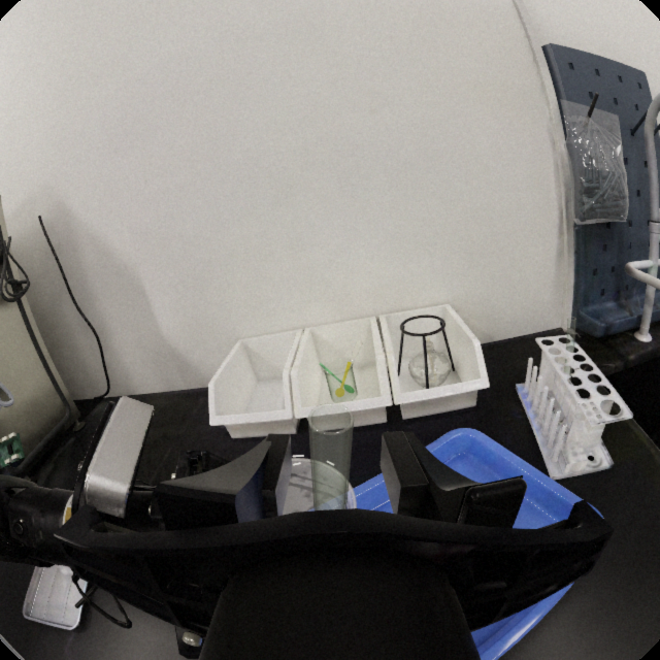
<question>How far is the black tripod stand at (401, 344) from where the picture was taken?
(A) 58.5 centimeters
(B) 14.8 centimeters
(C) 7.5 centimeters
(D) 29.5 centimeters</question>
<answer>(A) 58.5 centimeters</answer>
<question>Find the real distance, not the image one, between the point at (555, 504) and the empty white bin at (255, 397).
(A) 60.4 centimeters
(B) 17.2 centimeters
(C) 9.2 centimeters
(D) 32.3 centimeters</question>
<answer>(A) 60.4 centimeters</answer>
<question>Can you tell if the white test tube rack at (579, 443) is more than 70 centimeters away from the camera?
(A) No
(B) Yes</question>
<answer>(A) No</answer>
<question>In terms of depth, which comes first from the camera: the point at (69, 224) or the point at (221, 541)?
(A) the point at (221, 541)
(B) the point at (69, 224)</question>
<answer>(A) the point at (221, 541)</answer>
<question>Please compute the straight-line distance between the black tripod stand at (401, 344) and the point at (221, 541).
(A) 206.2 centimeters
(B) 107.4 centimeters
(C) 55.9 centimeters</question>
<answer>(C) 55.9 centimeters</answer>
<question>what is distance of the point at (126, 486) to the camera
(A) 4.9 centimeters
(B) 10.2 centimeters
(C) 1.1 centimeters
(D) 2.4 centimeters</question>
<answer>(B) 10.2 centimeters</answer>
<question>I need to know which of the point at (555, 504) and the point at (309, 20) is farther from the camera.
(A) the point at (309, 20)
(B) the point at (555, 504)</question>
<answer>(A) the point at (309, 20)</answer>
